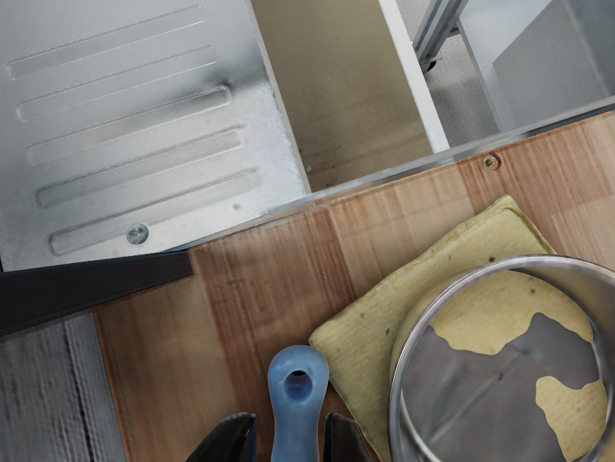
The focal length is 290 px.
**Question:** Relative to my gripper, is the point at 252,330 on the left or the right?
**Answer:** left

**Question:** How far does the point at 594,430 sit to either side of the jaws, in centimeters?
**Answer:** 11.4 cm right

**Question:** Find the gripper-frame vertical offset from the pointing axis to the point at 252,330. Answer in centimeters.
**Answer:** 3.3 cm up

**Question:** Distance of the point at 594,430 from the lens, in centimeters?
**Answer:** 10.9 cm

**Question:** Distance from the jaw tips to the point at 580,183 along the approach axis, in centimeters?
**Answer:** 1.5 cm

